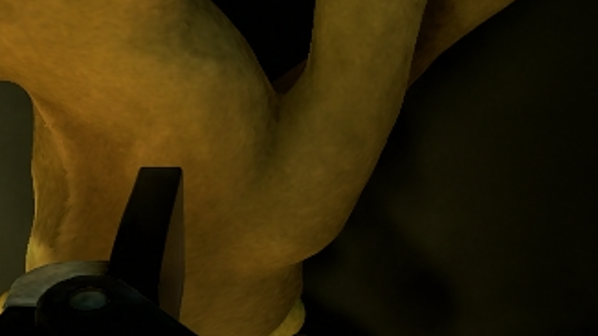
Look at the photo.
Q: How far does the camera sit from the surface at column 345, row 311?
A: It's about 315 millimetres away.
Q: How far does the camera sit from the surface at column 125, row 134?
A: It's about 216 millimetres away.
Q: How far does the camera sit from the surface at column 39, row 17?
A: It's about 198 millimetres away.
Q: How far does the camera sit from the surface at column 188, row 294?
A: It's about 227 millimetres away.
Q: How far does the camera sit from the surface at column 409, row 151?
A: It's about 282 millimetres away.
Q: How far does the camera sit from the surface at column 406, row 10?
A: It's about 211 millimetres away.
